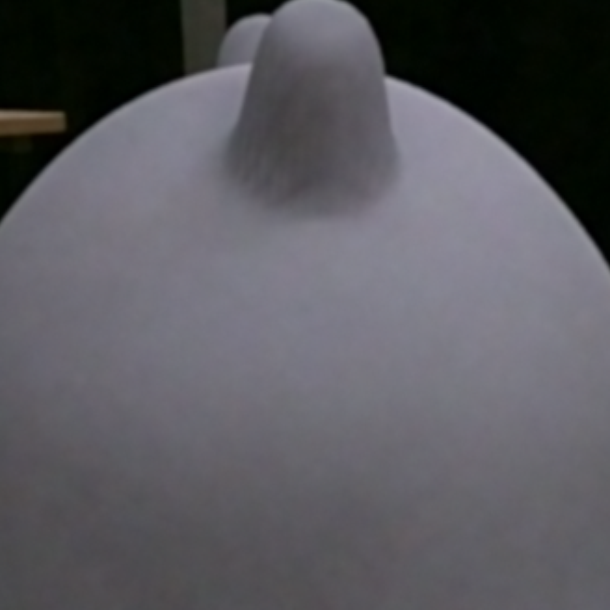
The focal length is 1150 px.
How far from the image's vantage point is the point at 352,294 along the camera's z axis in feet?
0.336

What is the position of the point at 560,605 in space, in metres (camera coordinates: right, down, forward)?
(0.024, 0.029, 0.107)

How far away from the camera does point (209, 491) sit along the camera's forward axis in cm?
9.8

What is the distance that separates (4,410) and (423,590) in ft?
0.139

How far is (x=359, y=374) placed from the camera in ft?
0.328

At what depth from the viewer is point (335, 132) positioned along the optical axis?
104 mm

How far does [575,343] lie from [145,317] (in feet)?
0.134

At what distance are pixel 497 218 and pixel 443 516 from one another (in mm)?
30

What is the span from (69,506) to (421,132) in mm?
50

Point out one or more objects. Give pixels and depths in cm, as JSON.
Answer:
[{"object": "white table lamp", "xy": [320, 326], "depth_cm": 10.1}]

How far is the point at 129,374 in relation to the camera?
0.334 ft

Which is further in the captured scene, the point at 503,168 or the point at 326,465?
the point at 503,168

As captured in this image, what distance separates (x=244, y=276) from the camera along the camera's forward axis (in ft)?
0.338

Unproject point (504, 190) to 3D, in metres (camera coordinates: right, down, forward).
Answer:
(0.020, -0.011, 0.117)

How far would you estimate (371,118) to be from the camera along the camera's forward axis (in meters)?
0.105

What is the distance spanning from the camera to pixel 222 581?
0.099 meters
